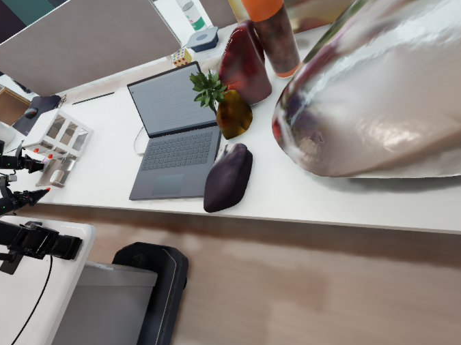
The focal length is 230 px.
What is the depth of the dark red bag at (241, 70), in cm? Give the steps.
True span ≈ 20.0 cm
Opposite edges: (232, 31), (250, 105)
Span in the image = √((250 − 232)² + (105 − 31)²) = 76 px
Distance from the camera = focal length × true span / span in the image = 230 × 20.0 / 76 = 60.5 cm
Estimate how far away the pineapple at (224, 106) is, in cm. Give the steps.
True span ≈ 20.1 cm
Opposite edges: (197, 74), (245, 131)
Span in the image = √((245 − 197)² + (131 − 74)²) = 75 px
Distance from the camera = focal length × true span / span in the image = 230 × 20.1 / 75 = 61.6 cm
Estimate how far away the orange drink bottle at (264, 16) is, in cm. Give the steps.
True span ≈ 8.6 cm
Opposite edges: (251, 20), (286, 11)
Span in the image = √((286 − 251)² + (20 − 11)²) = 36 px
Distance from the camera = focal length × true span / span in the image = 230 × 8.6 / 36 = 54.9 cm
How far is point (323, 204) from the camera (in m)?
0.48
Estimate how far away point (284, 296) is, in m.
1.09
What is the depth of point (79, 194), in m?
0.87
